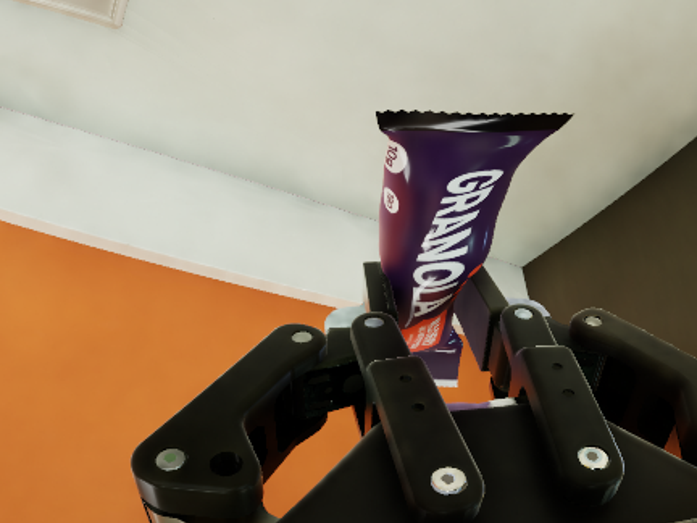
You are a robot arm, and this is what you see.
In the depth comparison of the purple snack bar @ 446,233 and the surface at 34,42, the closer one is the purple snack bar @ 446,233.
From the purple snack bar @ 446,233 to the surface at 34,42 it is 36 centimeters.
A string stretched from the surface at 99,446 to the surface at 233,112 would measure 28 centimeters.
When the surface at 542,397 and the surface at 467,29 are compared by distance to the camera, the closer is the surface at 542,397.
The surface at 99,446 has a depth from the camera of 31 centimeters.
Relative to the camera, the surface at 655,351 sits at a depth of 11 centimeters.
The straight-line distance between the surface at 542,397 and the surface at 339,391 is 5 centimeters.
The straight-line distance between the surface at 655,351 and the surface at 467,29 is 30 centimeters.
